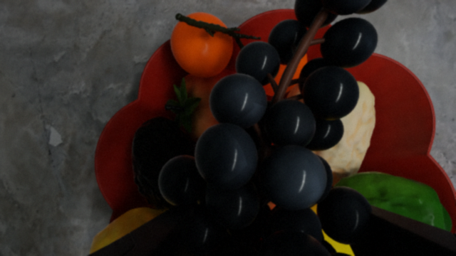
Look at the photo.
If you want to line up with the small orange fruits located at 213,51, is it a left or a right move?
Left
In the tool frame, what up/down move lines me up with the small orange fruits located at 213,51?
2.8 inches up
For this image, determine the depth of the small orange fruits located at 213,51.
6.0 inches
